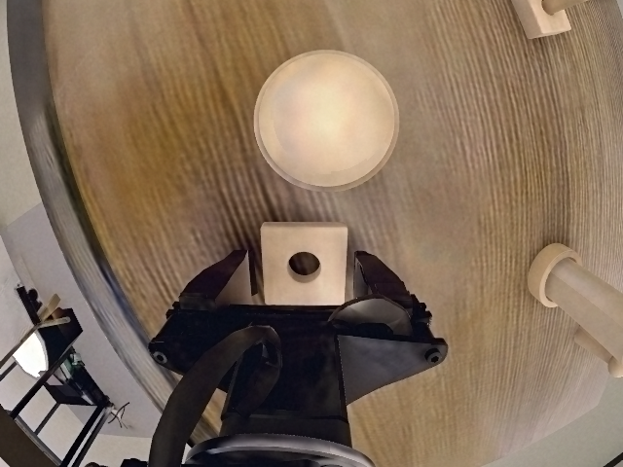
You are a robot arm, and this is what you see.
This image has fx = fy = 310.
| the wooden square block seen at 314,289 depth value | 0.161 m |
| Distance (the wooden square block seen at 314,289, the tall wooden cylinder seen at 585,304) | 0.152 m |
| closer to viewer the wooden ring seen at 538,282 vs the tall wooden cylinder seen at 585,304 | the tall wooden cylinder |
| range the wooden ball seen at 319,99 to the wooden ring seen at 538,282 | 0.175 m |
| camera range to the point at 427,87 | 0.137 m |
